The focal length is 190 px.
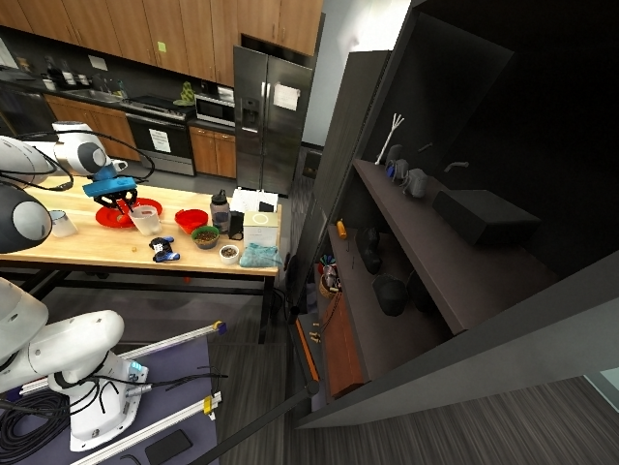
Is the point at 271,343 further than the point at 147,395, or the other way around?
the point at 271,343

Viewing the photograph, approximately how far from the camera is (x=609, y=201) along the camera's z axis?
0.421 metres

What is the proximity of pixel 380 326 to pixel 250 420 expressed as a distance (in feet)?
4.133

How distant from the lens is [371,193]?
0.631 m

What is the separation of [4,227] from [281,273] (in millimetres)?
1926

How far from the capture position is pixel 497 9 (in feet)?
1.433

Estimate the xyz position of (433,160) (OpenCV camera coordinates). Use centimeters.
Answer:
(59.3, -34.4, 88.5)

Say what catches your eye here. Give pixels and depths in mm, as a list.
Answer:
- red bowl (190, 223): 1008 mm
- teal cloth (264, 258): 916 mm
- water bottle (218, 218): 926 mm
- cardboard box (265, 229): 915 mm

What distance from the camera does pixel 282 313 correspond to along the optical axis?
1.800 meters

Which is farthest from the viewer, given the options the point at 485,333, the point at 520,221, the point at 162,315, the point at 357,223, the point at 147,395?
the point at 162,315

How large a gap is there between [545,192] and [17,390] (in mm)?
1721

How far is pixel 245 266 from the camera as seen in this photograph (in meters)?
0.877

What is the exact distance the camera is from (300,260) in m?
1.648

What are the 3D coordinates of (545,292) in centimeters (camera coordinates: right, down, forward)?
(26.8, 6.7, 21.0)

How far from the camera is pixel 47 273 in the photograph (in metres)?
1.317

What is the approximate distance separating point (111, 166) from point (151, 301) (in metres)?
1.415

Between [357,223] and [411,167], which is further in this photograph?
[357,223]

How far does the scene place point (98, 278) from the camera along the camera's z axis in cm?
165.0
